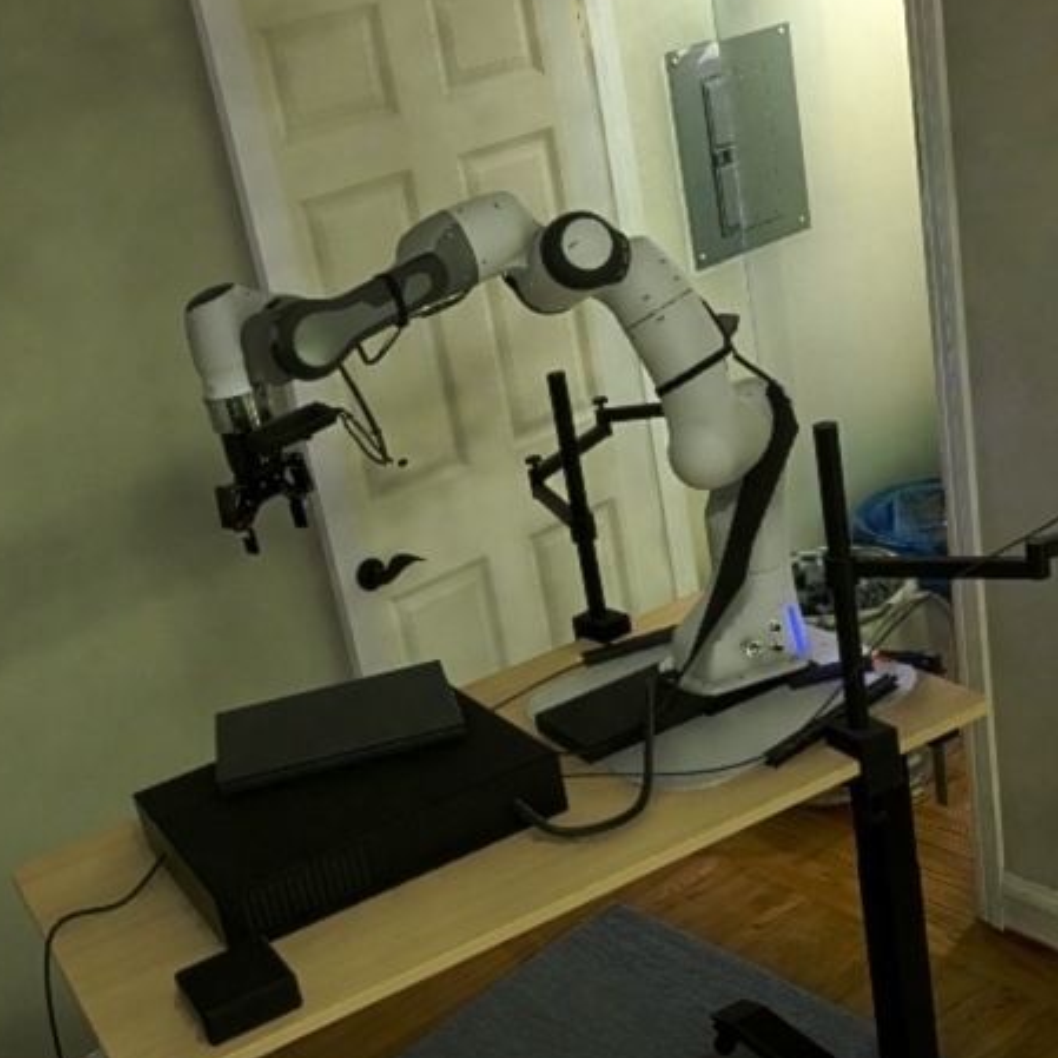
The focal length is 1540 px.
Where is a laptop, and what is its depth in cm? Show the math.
Position in the image: (305, 745)
Opposite edges: (217, 754), (454, 697)
Span in the image = √((454 − 217)² + (754 − 697)²) = 244 px
Actual span ≈ 33.8 cm
Distance from the camera = focal length × actual span ÷ span in the image = 1540 × 33.8 ÷ 244 = 213.3 cm
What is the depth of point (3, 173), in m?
2.607
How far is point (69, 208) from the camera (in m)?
2.682
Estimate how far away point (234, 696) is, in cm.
306.4
